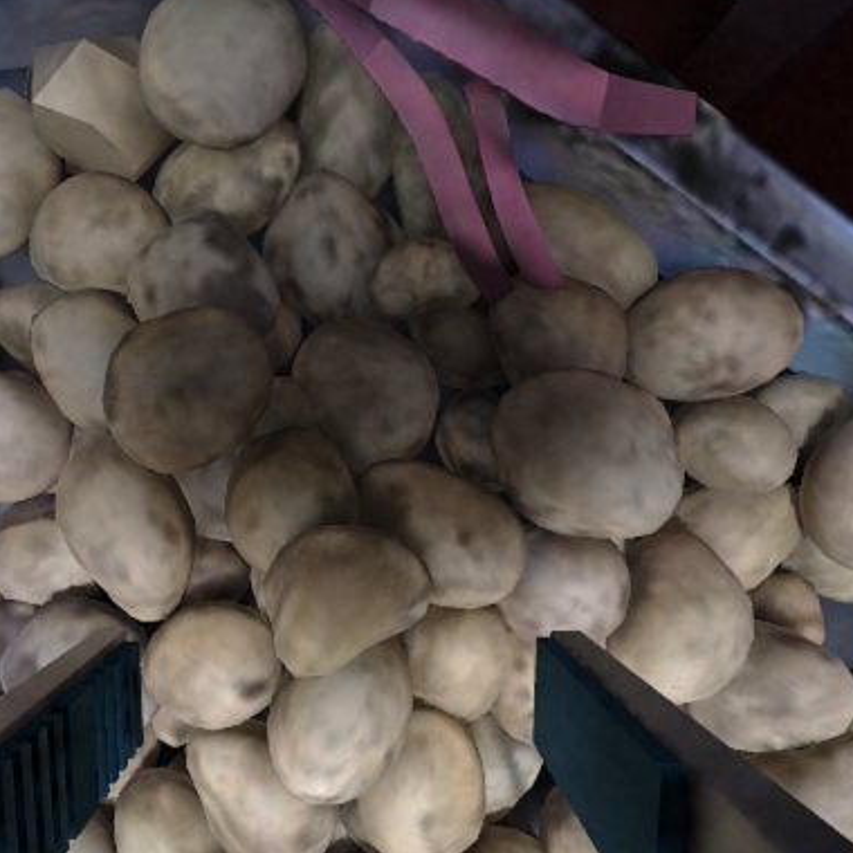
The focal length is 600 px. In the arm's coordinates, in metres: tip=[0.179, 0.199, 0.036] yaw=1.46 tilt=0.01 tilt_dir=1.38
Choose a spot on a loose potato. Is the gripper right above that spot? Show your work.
Loose potato: at (333, 618)
Where the gripper would land: (340, 630)
Offset right in the image: about -0.001 m
Offset up in the image: about 0.003 m
Image right, in the arm's axes = (cos(yaw), sin(yaw)) = (cos(1.46), sin(1.46)) = (0.111, 0.994)
Image up, in the arm's axes = (-sin(yaw), cos(yaw)) = (-0.994, 0.111)
Move = offset right * image right + offset up * image up = -0.001 * (0.111, 0.994) + 0.003 * (-0.994, 0.111) = (-0.003, -0.001) m
New position = tip + move = (0.179, 0.199) + (-0.003, -0.001) = (0.176, 0.198) m
Length of the move = sqrt((-0.003)^2 + (-0.001)^2) = 0.003 m
Lined up (within 0.02 m)? 0.003 < 0.02, so yes
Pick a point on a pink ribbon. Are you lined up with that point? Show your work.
Pink ribbon: at (494, 32)
Where the gripper would land: (340, 630)
Offset right in the image: about 0.040 m
Offset up in the image: about 0.148 m
Image right, in the arm's axes = (cos(yaw), sin(yaw)) = (cos(1.46), sin(1.46)) = (0.111, 0.994)
Image up, in the arm's axes = (-sin(yaw), cos(yaw)) = (-0.994, 0.111)
Move = offset right * image right + offset up * image up = 0.040 * (0.111, 0.994) + 0.148 * (-0.994, 0.111) = (-0.143, 0.056) m
New position = tip + move = (0.179, 0.199) + (-0.143, 0.056) = (0.036, 0.255) m
Length of the move = sqrt((-0.143)^2 + 0.056^2) = 0.154 m
Lined up (within 0.02 m)? 0.154 >= 0.02, so no
